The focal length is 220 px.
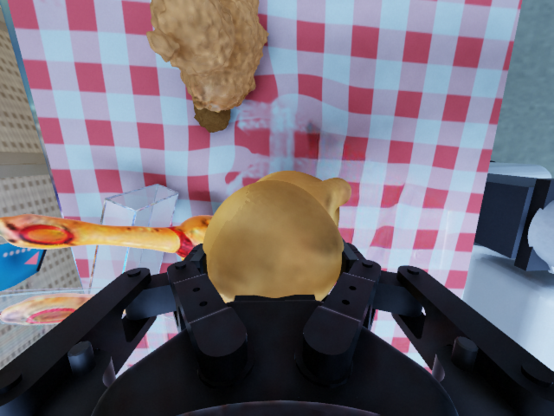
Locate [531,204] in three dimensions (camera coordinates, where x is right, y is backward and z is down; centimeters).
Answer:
(46.3, -40.1, -0.6)

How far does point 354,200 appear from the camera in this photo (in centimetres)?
39.4

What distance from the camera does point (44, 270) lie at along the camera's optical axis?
0.564m

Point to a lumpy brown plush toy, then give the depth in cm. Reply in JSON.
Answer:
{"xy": [214, 47], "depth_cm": 20.3}

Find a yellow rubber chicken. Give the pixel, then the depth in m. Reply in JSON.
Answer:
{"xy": [174, 239], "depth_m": 0.278}

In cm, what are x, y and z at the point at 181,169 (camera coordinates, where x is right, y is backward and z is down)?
(-16.4, -37.6, -6.6)

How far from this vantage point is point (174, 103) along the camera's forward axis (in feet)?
1.150

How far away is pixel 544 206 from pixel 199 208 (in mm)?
604

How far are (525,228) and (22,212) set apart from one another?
107.7 cm

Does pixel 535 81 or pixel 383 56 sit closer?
pixel 383 56

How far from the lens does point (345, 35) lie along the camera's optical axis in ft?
1.085

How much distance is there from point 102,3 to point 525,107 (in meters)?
1.605

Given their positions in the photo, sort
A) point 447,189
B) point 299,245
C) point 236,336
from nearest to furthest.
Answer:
point 236,336
point 299,245
point 447,189

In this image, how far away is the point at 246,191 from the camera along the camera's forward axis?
12.0 cm

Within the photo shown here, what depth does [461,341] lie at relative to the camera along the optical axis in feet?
0.205

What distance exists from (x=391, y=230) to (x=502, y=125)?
1166 millimetres

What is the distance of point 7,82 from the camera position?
543 mm

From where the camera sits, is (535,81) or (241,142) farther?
(535,81)

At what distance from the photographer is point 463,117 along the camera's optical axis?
0.362 meters
